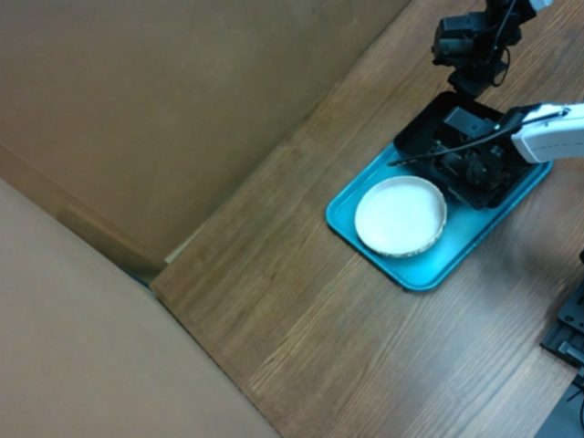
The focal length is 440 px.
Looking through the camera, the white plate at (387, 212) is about 94.9 cm away.
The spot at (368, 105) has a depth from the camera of 114.4 cm.
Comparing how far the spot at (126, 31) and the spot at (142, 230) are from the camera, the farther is the spot at (142, 230).
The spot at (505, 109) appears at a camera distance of 100.2 cm.
